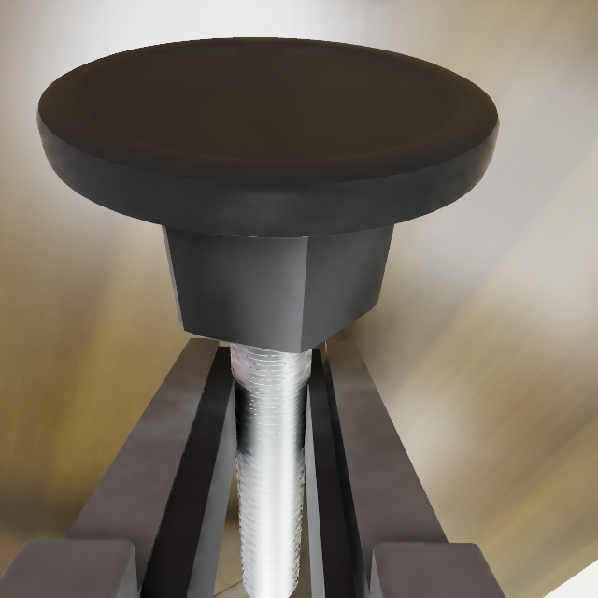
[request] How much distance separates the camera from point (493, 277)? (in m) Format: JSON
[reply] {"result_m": 0.240}
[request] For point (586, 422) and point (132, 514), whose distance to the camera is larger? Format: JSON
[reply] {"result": "point (586, 422)"}
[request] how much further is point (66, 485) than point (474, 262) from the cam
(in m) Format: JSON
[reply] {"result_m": 0.087}
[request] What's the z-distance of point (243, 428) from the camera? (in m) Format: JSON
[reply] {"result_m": 0.073}
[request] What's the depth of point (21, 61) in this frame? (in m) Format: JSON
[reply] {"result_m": 0.186}
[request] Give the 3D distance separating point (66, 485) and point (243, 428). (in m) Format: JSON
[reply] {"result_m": 0.291}
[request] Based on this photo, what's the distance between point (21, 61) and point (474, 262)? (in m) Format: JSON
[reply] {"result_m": 0.178}
